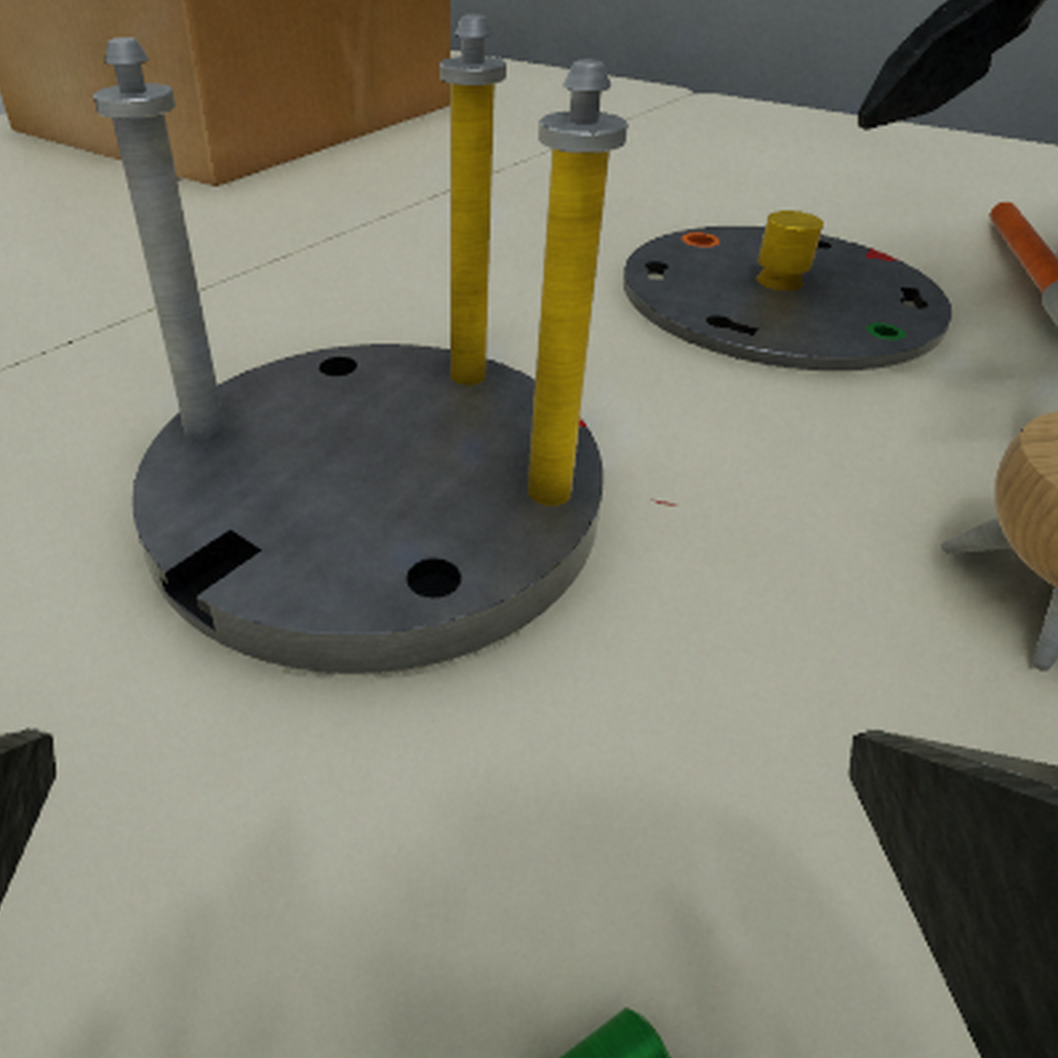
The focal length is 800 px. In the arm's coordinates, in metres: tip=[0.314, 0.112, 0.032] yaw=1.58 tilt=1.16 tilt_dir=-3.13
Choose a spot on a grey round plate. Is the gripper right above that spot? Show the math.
Grey round plate: at (755, 307)
Spot straight below the gripper: (451, 1052)
Error right in the image ≈ 0.128 m
Error up in the image ≈ 0.251 m
Image right, in the arm's axes = (cos(yaw), sin(yaw)) = (cos(1.58), sin(1.58)) = (-0.009, 1.000)
Image up, in the arm's axes = (-sin(yaw), cos(yaw)) = (-1.000, -0.009)
Move = error right × image right + error up × image up = 0.128 × (-0.009, 1.000) + 0.251 × (-1.000, -0.009) = (-0.252, 0.126) m
Target = tip + move = (0.314, 0.112) + (-0.252, 0.126) = (0.062, 0.238) m
Length of the move = √((-0.252)² + 0.126²) = 0.282 m
Lined up (within 0.02 m)? 0.282 ≥ 0.02, so no
